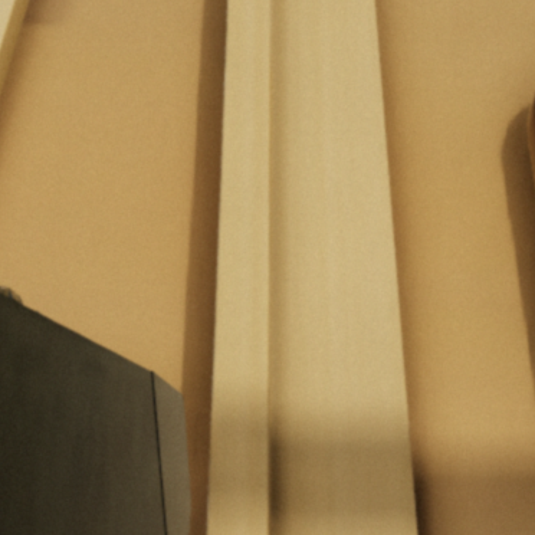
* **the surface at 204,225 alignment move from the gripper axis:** Left by 19 mm, down by 15 mm
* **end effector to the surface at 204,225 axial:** 52 mm
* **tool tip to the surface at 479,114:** 72 mm
